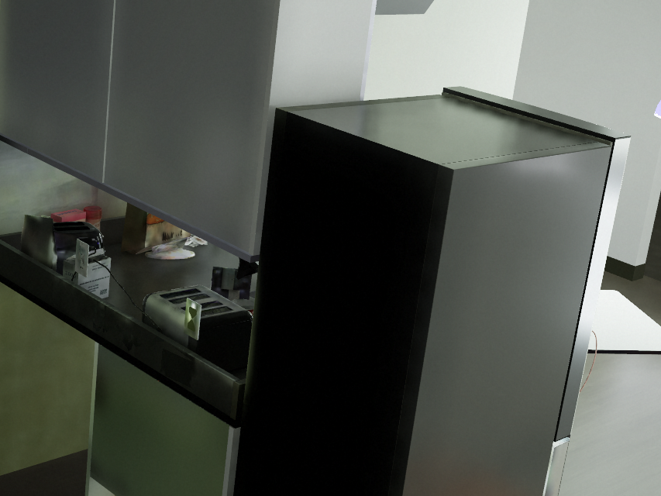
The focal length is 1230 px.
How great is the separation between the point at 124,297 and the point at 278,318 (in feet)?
3.553

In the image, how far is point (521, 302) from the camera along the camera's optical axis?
313.4cm

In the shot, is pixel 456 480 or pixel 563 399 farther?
pixel 563 399

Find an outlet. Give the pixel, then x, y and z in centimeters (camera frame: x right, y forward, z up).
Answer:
[80,268], at (-78.6, 389.8, -6.5)

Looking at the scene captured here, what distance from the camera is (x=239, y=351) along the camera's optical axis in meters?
3.704

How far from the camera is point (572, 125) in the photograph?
3307 millimetres

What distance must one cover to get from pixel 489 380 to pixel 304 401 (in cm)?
48.4

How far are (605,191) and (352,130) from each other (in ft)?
2.400

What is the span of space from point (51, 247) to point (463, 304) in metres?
1.672

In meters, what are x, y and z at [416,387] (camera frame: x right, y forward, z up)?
(0.205, 2.939, -0.331)

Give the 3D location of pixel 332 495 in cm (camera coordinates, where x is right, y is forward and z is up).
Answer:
(0.4, 320.7, -64.3)

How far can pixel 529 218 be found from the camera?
304.2 centimetres

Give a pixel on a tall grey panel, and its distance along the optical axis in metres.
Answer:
(580, 353), 3.436 metres

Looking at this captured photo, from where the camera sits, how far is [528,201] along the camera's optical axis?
3014 millimetres

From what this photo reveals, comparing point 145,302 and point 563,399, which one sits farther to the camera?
point 145,302

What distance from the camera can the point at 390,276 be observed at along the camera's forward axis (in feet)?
9.676

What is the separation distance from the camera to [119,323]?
3.789 meters

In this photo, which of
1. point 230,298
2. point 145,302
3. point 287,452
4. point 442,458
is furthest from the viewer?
point 230,298

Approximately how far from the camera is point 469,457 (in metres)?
3.188
